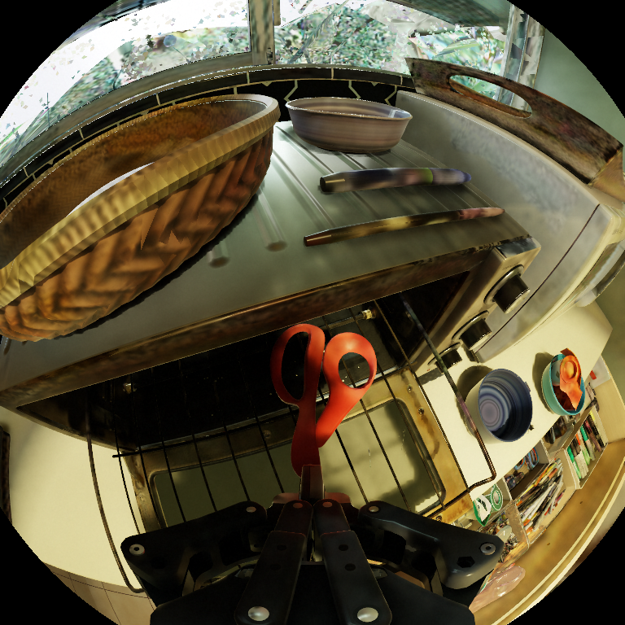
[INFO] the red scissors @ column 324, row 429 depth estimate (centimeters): 17
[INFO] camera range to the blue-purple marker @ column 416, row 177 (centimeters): 15
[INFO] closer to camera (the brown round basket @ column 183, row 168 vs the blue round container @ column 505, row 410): brown round basket
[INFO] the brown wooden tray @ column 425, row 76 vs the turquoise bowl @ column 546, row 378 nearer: brown wooden tray
